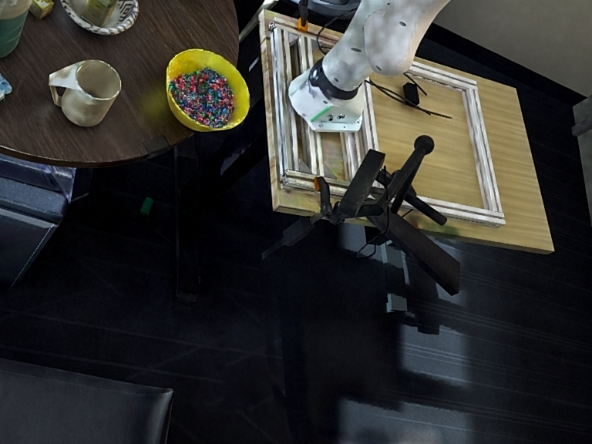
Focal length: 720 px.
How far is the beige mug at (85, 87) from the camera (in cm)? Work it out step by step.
Real span ≈ 11.5 cm
Opposite edges: (75, 63), (100, 121)
Span in the image = sqrt((100 - 75)^2 + (121 - 63)^2) = 63 px
Distance = focal length * real span / span in the image = 720 * 11.5 / 63 = 131.4 cm
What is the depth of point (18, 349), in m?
2.07
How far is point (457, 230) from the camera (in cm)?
205.5
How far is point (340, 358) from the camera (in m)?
2.64
